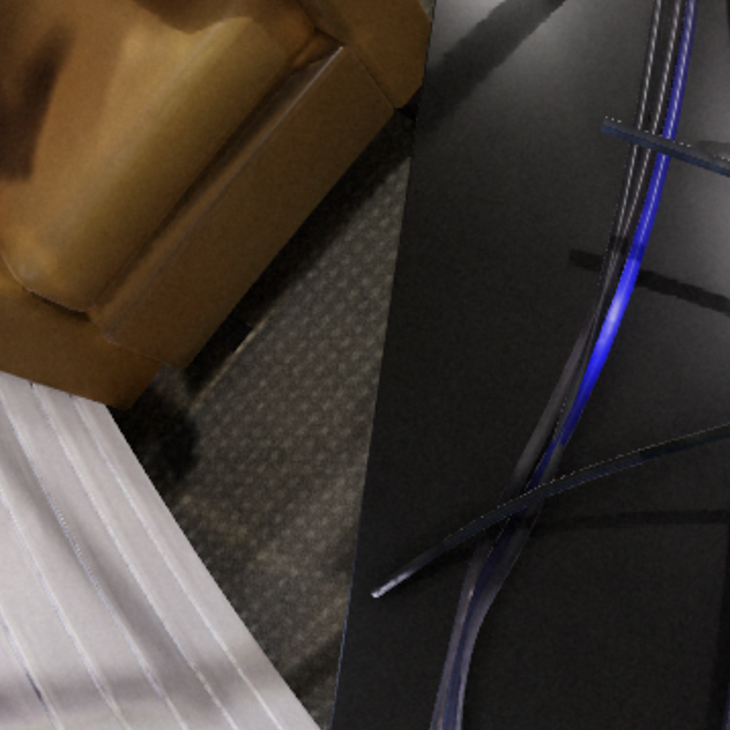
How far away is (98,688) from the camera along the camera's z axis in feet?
2.098

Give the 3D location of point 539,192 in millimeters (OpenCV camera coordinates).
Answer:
(65, -64, 284)

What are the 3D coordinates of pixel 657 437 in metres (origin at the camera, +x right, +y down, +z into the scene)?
(0.096, 0.025, 0.248)

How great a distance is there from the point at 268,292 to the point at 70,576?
2.011ft

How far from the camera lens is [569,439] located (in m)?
0.260

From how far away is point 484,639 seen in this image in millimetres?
255

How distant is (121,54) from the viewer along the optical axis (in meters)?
0.864

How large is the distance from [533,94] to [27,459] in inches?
28.21

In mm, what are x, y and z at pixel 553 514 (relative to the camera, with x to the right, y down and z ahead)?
(62, 51, 256)

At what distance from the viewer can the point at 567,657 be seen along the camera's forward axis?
0.243m

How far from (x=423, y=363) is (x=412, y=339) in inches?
0.41

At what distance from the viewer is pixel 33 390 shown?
0.951 meters

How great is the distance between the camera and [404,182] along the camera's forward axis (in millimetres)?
1176

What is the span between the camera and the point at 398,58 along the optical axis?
98.0 cm

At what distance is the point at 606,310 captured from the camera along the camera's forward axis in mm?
264
